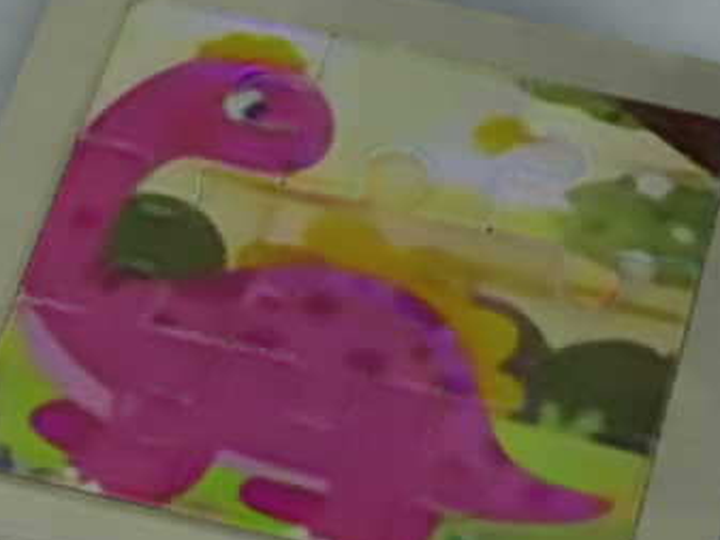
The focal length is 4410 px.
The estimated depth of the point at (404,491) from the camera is 577mm.
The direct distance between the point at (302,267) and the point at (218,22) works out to 47mm.
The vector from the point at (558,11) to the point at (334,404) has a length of 84mm.
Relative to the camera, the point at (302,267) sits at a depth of 601mm.
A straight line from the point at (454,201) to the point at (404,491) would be 51mm long.
